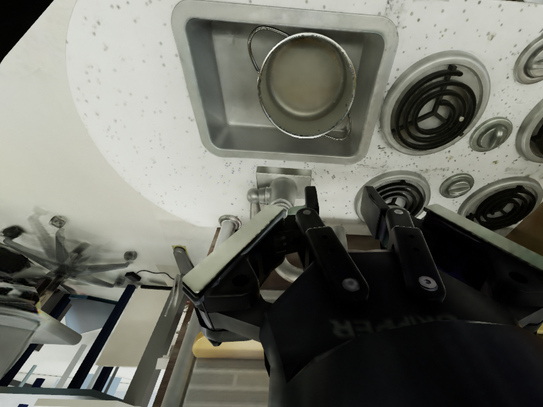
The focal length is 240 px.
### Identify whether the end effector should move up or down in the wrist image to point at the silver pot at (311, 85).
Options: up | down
up

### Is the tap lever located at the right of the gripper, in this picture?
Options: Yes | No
No

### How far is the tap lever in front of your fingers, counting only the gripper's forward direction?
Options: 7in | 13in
7in

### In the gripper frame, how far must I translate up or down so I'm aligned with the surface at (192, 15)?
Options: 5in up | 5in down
5in up

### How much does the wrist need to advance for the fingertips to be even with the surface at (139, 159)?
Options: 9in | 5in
9in

